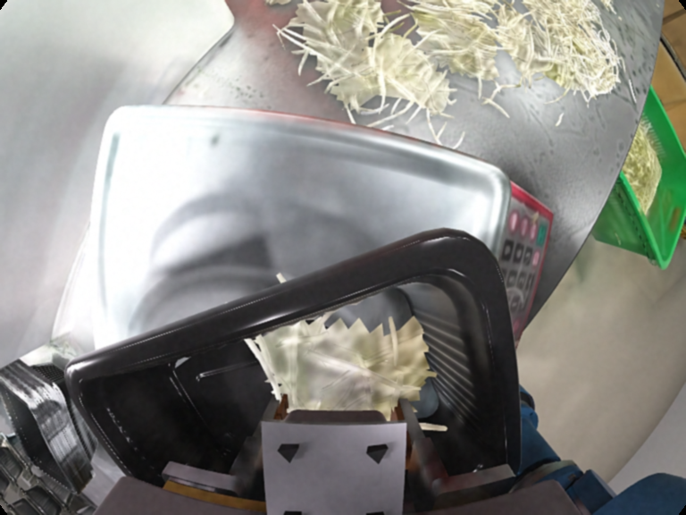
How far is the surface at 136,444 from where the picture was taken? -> 97 millimeters
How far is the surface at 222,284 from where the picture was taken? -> 128 millimeters
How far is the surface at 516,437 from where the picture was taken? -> 82 millimeters
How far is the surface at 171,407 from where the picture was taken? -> 129 millimeters
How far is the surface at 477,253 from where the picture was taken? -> 71 millimeters
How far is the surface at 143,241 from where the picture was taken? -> 122 millimeters
